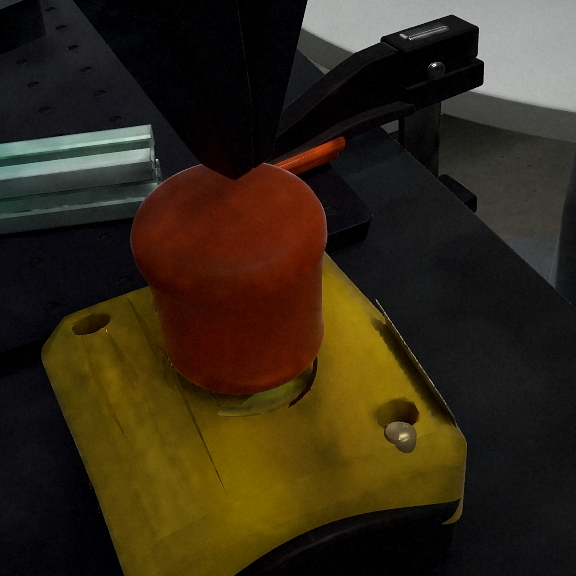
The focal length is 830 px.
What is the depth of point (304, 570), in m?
0.173
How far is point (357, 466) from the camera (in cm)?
16.6
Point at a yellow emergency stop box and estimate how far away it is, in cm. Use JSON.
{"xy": [349, 469], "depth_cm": 16.6}
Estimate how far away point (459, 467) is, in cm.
17.7
